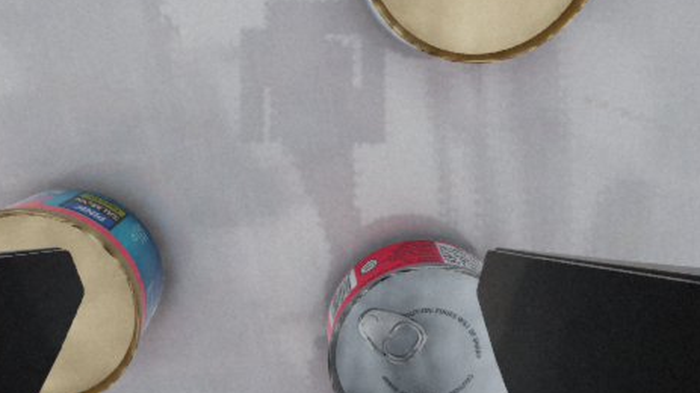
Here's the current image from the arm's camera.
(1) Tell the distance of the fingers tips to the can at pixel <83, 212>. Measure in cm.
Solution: around 14.8 cm
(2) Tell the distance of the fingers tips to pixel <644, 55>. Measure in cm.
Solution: around 21.1 cm
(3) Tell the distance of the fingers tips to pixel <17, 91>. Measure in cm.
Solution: around 19.4 cm
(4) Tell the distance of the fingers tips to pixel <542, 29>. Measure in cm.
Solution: around 14.3 cm
